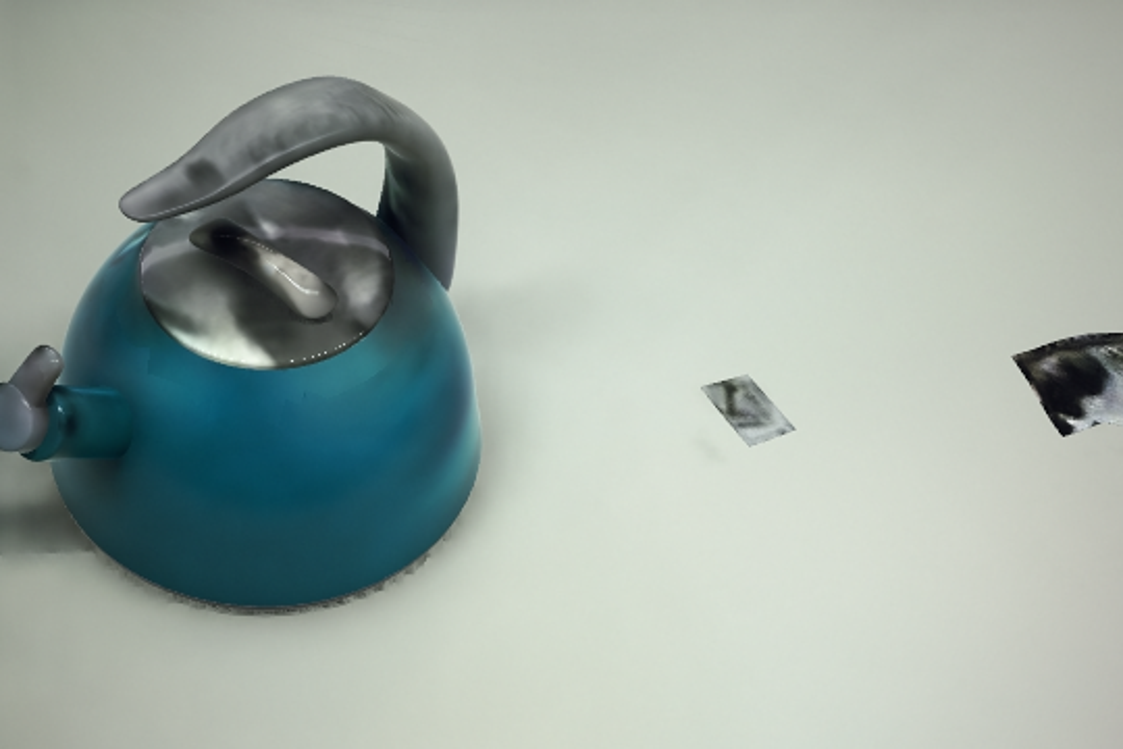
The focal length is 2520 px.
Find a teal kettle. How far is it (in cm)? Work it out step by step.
Location: (231, 489)
Endpoints: (143, 582), (435, 131)
Span in pixels = √((435 - 143)² + (582 - 131)²) = 537 px
True span ≈ 14.8 cm
Distance from the camera = focal length · true span / span in pixels = 2520 · 14.8 / 537 = 69.5 cm
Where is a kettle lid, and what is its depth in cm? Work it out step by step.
Location: (258, 273)
Endpoints: (157, 324), (382, 234)
Span in pixels = √((382 - 157)² + (324 - 234)²) = 242 px
True span ≈ 6.8 cm
Distance from the camera = focal length · true span / span in pixels = 2520 · 6.8 / 242 = 70.8 cm
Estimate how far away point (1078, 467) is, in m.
0.770
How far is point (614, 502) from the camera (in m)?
0.740
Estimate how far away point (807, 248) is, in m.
0.819
